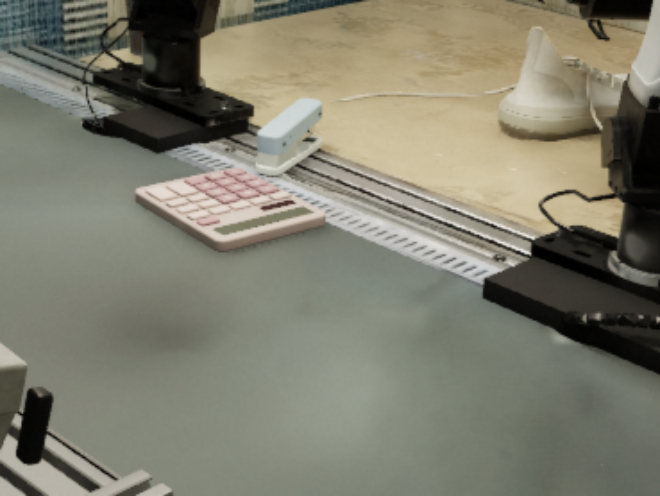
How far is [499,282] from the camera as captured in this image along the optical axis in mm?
1067

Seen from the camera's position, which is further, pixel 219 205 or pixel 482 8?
pixel 482 8

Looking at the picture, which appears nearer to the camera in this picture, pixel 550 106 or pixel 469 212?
pixel 469 212

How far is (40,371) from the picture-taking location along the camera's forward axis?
3.081ft

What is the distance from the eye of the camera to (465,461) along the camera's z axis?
0.857m

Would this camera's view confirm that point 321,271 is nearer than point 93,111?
Yes

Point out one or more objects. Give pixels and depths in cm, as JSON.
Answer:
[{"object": "pink calculator", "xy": [247, 203], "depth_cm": 120.3}, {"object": "light blue stapler", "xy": [299, 120], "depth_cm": 132.6}]

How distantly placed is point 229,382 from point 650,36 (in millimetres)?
411

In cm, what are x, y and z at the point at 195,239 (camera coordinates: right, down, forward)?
(-11.5, -0.8, 116.2)

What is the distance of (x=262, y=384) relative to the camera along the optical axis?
936 mm

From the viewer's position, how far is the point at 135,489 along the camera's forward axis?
776mm

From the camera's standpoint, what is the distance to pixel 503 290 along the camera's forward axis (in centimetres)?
106.1

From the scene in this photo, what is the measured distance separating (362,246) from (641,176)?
0.249 m

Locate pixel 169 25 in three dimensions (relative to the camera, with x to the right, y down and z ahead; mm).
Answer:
(-170, -234, 1424)

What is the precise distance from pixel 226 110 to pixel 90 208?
243 mm

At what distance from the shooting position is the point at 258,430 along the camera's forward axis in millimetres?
880

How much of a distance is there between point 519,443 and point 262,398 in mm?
176

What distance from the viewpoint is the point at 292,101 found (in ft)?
5.025
